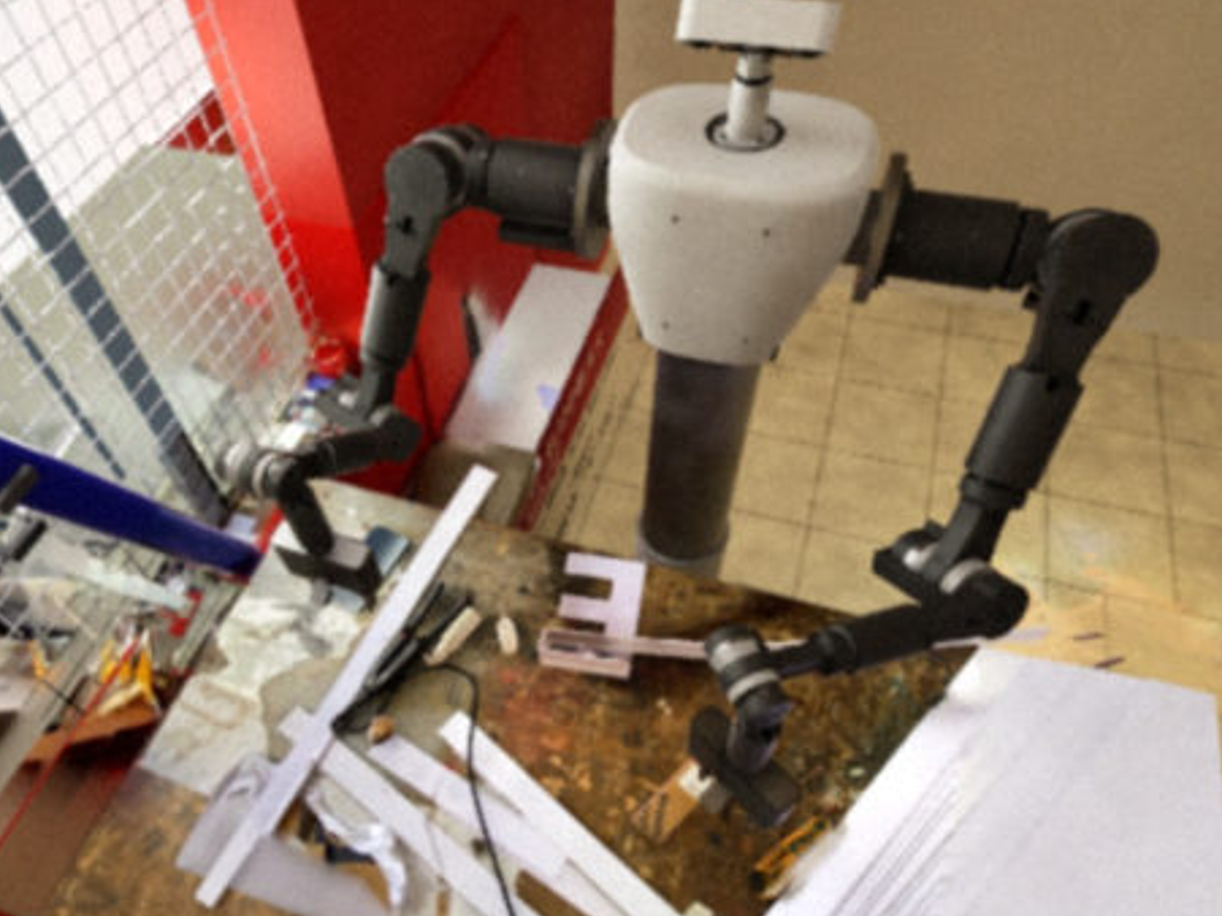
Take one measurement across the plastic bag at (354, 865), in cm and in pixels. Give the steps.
Physical size ≈ 22.7 cm
Opposite edges: (264, 829), (408, 887)
Size in the image = sqrt((408 - 264)^2 + (887 - 829)^2) = 155 px
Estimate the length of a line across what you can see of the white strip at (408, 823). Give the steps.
Physical size ≈ 36.6 cm
Opposite edges: (322, 745), (508, 914)
Size in the image = sqrt((508 - 322)^2 + (914 - 745)^2) = 251 px
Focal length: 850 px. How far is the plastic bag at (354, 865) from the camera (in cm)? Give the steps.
Distance = focal length * physical size / size in the image = 850 * 22.7 / 155 = 124.5 cm
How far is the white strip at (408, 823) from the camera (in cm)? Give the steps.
Distance = focal length * physical size / size in the image = 850 * 36.6 / 251 = 123.9 cm
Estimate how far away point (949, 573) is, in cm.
102.9
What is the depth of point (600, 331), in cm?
242.1
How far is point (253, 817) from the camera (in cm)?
121.7
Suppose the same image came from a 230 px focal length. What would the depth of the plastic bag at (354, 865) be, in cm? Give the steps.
Distance = focal length * physical size / size in the image = 230 * 22.7 / 155 = 33.7 cm
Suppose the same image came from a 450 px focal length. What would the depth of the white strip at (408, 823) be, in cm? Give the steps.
Distance = focal length * physical size / size in the image = 450 * 36.6 / 251 = 65.6 cm
